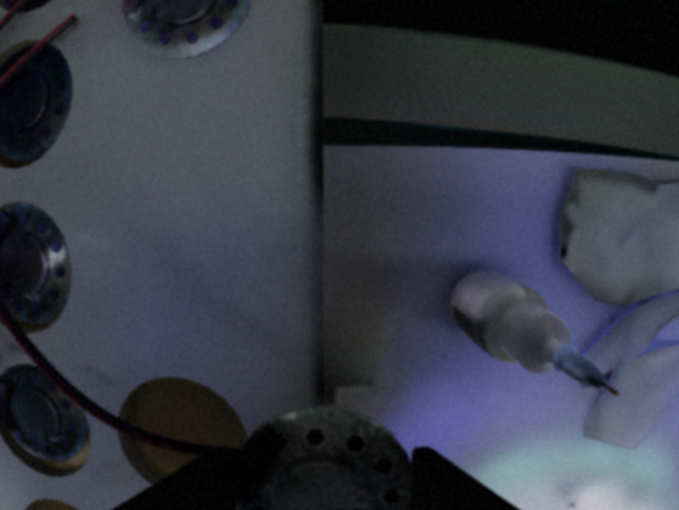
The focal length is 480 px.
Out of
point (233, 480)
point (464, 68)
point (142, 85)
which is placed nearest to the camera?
point (233, 480)

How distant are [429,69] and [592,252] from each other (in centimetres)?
10.7

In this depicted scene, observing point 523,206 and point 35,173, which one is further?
point 523,206

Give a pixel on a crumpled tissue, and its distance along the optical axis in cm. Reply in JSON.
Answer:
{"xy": [622, 249], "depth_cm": 19.7}

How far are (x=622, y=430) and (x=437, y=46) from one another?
0.21 metres

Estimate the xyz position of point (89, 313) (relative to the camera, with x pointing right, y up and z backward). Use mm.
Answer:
(-58, -14, -101)

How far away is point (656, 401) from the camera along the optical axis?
20.5 cm

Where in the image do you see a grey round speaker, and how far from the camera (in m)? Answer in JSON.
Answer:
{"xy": [322, 461], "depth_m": 0.069}

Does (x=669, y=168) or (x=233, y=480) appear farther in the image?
(x=669, y=168)

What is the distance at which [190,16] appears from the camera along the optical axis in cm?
9.1

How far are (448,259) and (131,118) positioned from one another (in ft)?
0.48

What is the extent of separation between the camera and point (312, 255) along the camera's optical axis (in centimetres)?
10.0

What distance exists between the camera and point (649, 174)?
203 mm

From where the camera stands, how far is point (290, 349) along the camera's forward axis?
0.10 meters

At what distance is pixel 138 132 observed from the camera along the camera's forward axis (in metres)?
0.10

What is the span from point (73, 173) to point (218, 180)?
3.6 centimetres

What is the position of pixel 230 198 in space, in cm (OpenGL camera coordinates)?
(-2.3, 1.2, -9.9)

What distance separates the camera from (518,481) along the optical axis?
21.7 centimetres

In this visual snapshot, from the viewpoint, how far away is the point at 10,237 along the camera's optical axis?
0.327 ft
